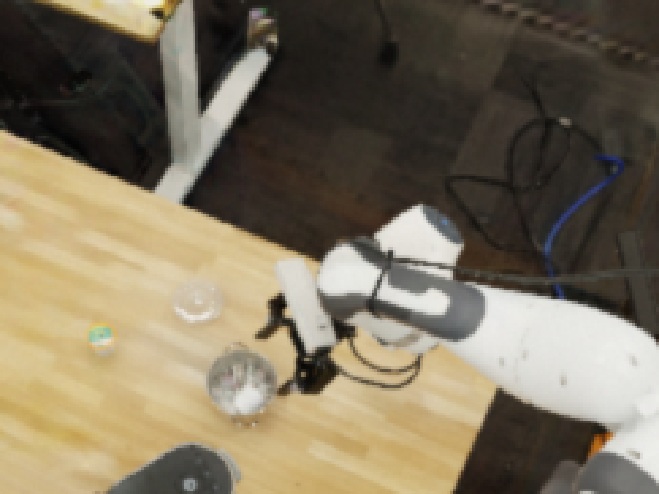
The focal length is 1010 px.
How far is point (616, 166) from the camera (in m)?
2.823
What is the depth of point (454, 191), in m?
2.791
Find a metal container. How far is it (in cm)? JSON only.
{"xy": [223, 397], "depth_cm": 173.7}
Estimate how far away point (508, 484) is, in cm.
244.1
